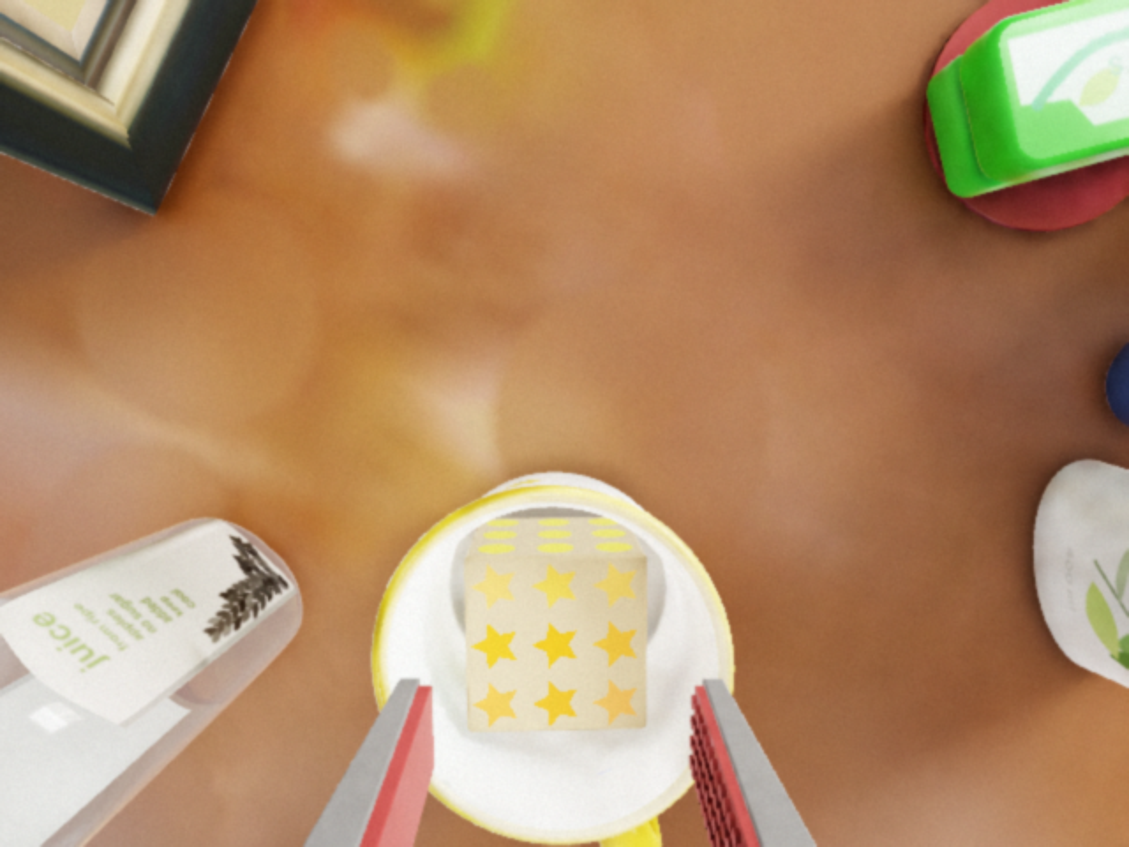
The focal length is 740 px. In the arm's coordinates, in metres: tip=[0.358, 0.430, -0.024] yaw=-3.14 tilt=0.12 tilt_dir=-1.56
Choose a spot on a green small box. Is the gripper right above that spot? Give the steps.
Green small box: at (949, 142)
Where the gripper would land: (562, 642)
Gap right in the image ~ 0.143 m
Gap up in the image ~ 0.168 m
Image right, in the arm's axes = (cos(yaw), sin(yaw)) = (cos(-3.14), sin(-3.14)) = (-1.000, -0.002)
Image up, in the arm's axes = (-sin(yaw), cos(yaw)) = (0.002, -1.000)
Move = gap right * image right + gap up * image up = 0.143 * (-1.000, -0.002) + 0.168 * (0.002, -1.000) = (-0.143, -0.168) m
Target = tip + move = (0.358, 0.430) + (-0.143, -0.168) = (0.215, 0.262) m
Length of the move = sqrt((-0.143)**2 + (-0.168)**2) = 0.221 m
Lined up (within 0.02 m)? 0.221 >= 0.02, so no
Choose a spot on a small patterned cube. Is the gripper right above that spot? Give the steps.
Small patterned cube: at (521, 604)
Where the gripper would land: (562, 642)
Gap right in the image ~ -0.013 m
Gap up in the image ~ 0.012 m
Image right, in the arm's axes = (cos(yaw), sin(yaw)) = (cos(-3.14), sin(-3.14)) = (-1.000, -0.002)
Image up, in the arm's axes = (-sin(yaw), cos(yaw)) = (0.002, -1.000)
Move = gap right * image right + gap up * image up = -0.013 * (-1.000, -0.002) + 0.012 * (0.002, -1.000) = (0.013, -0.012) m
Target = tip + move = (0.358, 0.430) + (0.013, -0.012) = (0.371, 0.418) m
Length of the move = sqrt(0.013**2 + (-0.012)**2) = 0.018 m
Lined up (within 0.02 m)? 0.018 < 0.02, so yes
